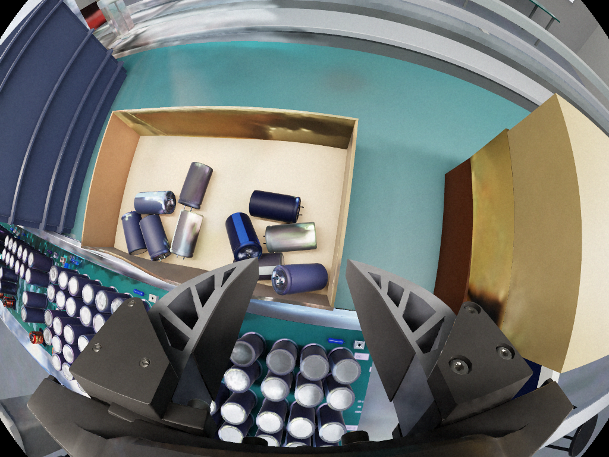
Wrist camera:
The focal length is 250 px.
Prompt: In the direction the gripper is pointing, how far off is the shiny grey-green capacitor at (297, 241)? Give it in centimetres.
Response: 16.6 cm

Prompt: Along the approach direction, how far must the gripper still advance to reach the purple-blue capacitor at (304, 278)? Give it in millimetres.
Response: 130 mm

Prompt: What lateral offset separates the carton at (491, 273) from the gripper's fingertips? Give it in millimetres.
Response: 194 mm right

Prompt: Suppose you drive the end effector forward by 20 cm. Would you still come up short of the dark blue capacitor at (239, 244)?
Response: no

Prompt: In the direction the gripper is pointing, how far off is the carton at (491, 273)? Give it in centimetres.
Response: 6.1 cm

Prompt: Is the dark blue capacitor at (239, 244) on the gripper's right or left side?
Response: left

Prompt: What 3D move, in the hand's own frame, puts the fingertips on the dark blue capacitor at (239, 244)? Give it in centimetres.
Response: 7.0 cm left, 4.8 cm down, 14.4 cm forward

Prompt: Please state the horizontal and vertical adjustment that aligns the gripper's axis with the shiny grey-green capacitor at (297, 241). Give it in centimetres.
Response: 0.5 cm left, 5.5 cm down

